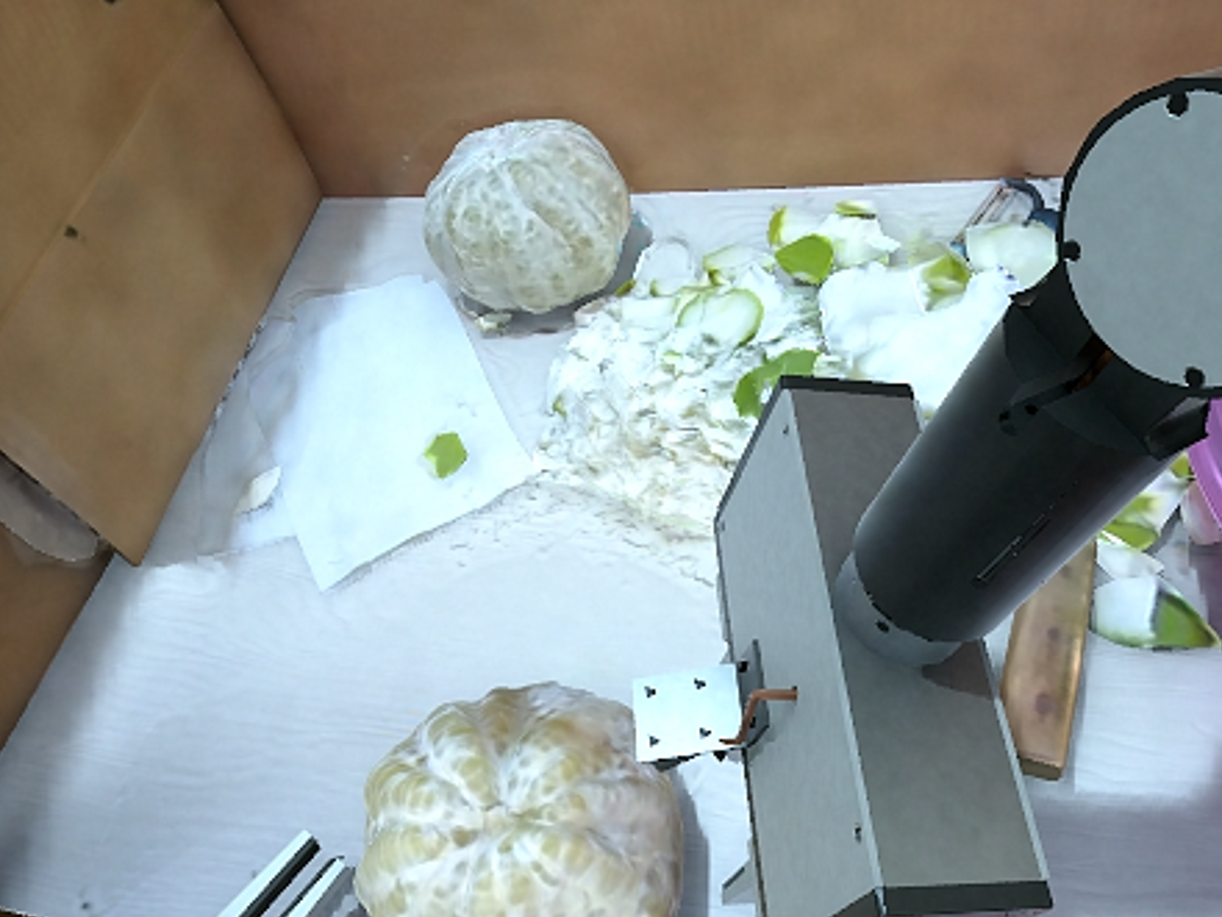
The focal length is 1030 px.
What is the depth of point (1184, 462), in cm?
48.7
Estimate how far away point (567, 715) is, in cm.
39.5
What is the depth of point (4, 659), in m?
0.521
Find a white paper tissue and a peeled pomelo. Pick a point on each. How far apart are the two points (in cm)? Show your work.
White paper tissue: pixel (412, 368), depth ≈ 62.2 cm
Peeled pomelo: pixel (537, 182), depth ≈ 56.9 cm
Difference across the image ≈ 12.8 cm
Depth difference = 62.2 - 56.9 = 5.3 cm
Distance = √(difference across the image² + depth difference²) = √(12.8² + 5.3²) = 13.9 cm
